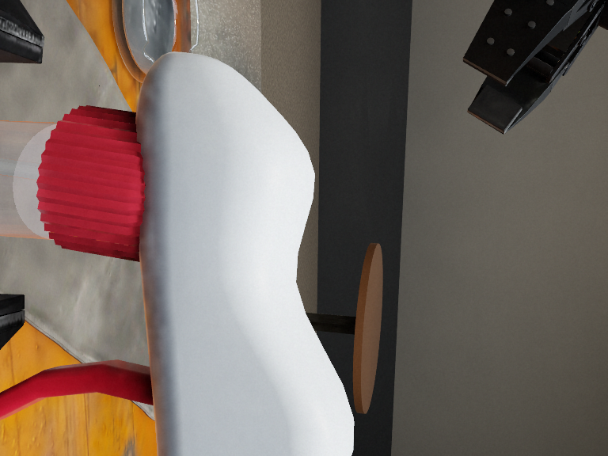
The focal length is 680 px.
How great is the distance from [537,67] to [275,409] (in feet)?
1.17

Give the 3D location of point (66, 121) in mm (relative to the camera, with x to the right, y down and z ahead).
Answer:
(-47, -21, 136)

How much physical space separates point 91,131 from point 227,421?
0.06 metres

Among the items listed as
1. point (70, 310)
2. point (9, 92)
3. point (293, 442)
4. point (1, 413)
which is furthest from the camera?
point (70, 310)

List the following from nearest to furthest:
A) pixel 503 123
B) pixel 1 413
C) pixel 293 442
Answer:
pixel 293 442 → pixel 1 413 → pixel 503 123

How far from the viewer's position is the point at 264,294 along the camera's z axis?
12.6cm

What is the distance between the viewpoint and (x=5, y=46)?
141mm

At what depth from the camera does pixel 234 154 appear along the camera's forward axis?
0.12m

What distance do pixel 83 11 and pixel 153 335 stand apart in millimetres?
390

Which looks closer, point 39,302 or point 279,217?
point 279,217

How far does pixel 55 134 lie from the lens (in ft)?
0.44

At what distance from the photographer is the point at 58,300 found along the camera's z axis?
0.45 metres

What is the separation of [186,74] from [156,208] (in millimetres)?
27

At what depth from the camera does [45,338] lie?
441 mm

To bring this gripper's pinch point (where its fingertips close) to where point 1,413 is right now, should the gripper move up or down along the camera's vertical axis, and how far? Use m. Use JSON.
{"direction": "down", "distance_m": 0.050}

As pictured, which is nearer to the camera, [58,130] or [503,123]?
[58,130]

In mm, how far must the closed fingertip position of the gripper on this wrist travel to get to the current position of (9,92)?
247

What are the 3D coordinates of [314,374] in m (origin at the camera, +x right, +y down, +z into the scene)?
(0.002, 0.027, 0.126)

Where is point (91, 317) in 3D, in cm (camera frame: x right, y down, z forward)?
(-15.2, 6.4, 48.8)

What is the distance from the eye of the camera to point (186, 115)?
0.414ft

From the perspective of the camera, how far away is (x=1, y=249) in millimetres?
385

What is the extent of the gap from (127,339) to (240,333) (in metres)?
0.45

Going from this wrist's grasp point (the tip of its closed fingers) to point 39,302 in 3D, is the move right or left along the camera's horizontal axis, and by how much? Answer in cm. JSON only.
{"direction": "left", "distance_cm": 9.0}

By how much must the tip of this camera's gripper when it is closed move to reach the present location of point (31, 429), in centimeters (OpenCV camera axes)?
(-9.8, 13.9, 27.0)

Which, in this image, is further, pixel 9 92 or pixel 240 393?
pixel 9 92

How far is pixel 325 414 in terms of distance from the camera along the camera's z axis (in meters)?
0.12

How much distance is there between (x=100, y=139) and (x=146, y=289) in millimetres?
30
